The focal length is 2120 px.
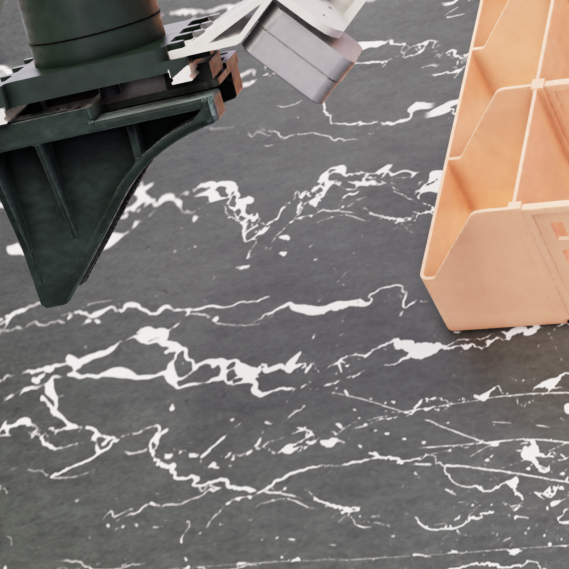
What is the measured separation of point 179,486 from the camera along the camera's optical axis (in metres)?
1.100

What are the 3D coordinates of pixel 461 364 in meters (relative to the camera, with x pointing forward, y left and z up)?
(1.080, -0.090, -0.041)

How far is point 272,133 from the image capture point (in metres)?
1.249

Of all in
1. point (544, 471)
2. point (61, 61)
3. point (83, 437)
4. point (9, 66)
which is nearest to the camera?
point (61, 61)

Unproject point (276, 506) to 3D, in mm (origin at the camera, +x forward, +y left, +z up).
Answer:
(1067, 4, -112)

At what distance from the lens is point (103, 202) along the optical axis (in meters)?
0.894

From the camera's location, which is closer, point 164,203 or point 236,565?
point 236,565

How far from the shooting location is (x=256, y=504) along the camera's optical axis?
107.3 cm

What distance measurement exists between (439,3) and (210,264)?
0.712ft

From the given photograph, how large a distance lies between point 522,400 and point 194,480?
0.177m

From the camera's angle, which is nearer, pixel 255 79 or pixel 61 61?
pixel 61 61

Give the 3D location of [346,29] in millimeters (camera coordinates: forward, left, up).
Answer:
(1283, -38, 155)

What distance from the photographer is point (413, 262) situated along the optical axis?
1138mm

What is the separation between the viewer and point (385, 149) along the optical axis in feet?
3.946

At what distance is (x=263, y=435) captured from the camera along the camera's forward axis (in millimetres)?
1100

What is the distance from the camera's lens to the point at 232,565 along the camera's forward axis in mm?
1054

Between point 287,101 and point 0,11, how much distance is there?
0.286 meters

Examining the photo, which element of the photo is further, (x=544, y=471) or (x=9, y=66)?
(x=9, y=66)

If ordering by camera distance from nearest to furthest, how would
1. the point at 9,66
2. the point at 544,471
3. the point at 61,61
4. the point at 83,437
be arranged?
the point at 61,61 → the point at 544,471 → the point at 83,437 → the point at 9,66

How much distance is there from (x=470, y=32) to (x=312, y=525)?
13.38 inches

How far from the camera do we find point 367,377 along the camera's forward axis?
109.8cm

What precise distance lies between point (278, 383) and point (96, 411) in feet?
0.353

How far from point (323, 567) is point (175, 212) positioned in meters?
0.286
